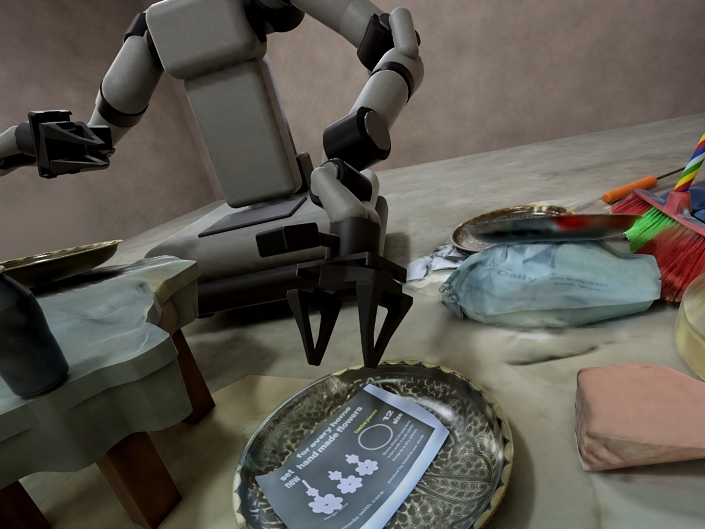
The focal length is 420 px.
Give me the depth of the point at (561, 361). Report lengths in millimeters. 533 millimeters
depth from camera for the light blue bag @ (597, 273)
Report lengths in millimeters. 589 millimeters
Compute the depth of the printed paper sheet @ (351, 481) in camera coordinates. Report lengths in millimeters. 421 millimeters
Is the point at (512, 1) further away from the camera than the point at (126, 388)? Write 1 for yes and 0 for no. 1
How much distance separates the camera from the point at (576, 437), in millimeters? 407 millimeters
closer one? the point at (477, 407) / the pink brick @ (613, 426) The pink brick @ (613, 426)
